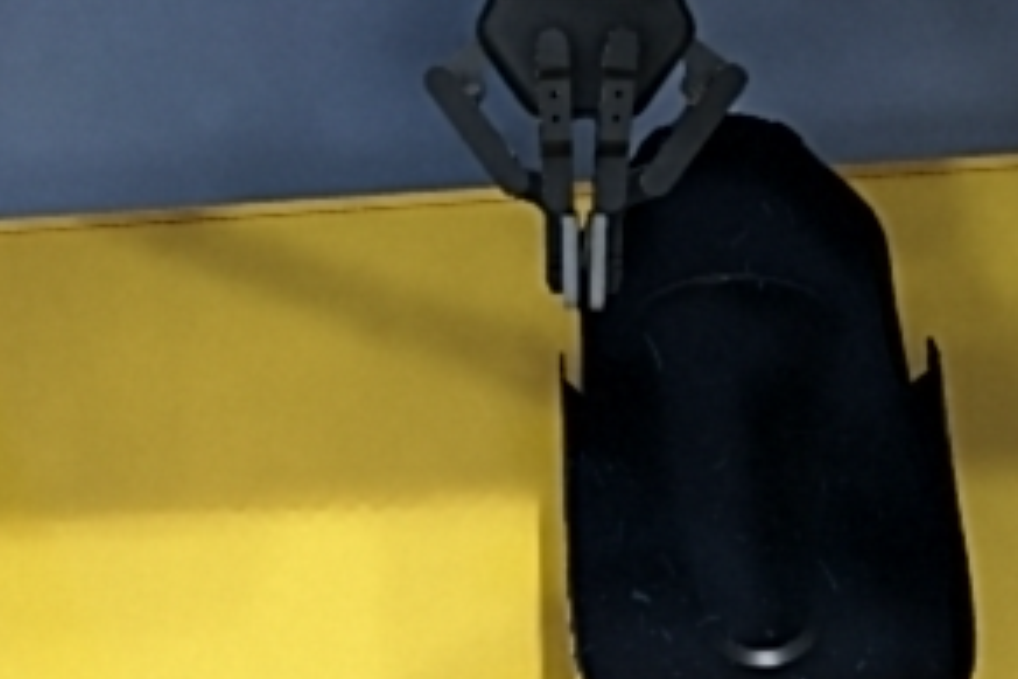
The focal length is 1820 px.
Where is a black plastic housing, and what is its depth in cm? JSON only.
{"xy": [781, 491], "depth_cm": 70.7}
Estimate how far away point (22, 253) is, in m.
0.893
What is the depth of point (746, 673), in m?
0.659
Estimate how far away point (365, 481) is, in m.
0.790
